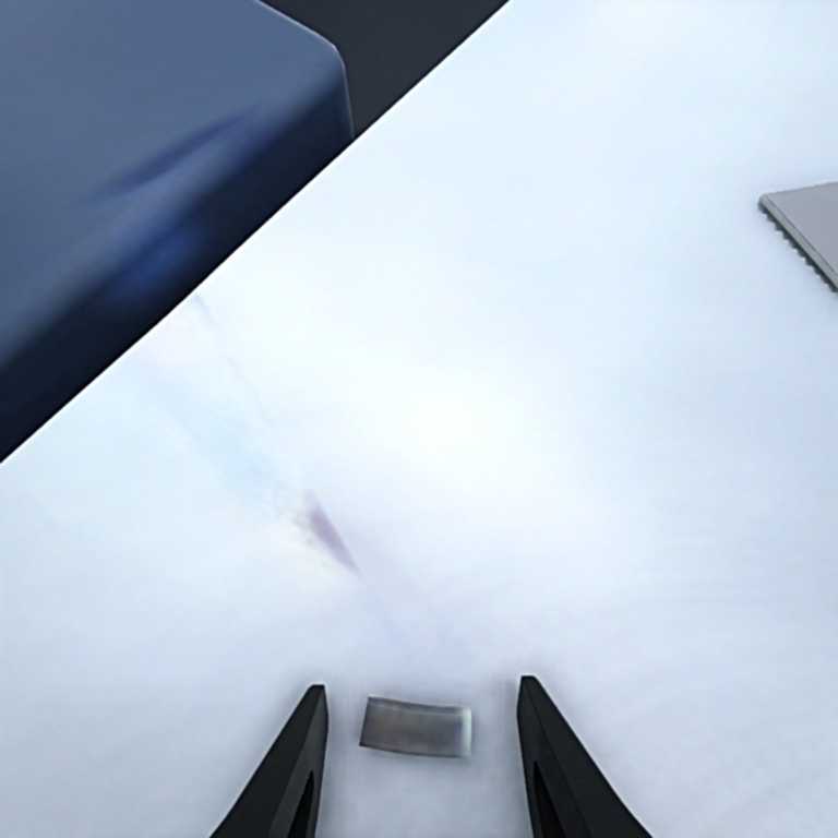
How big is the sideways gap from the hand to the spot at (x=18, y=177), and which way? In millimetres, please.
181 to the left
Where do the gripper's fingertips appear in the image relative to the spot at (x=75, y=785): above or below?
above
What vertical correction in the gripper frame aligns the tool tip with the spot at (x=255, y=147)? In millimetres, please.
134 up
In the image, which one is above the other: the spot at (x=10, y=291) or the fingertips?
the spot at (x=10, y=291)
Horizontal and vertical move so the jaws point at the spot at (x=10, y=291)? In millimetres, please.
168 to the left; 75 up
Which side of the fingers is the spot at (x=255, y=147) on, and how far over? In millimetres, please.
81 to the left
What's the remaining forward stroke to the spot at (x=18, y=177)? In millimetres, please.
159
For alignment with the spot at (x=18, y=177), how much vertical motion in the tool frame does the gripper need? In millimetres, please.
119 up
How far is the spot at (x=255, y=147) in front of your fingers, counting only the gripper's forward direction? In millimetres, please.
186
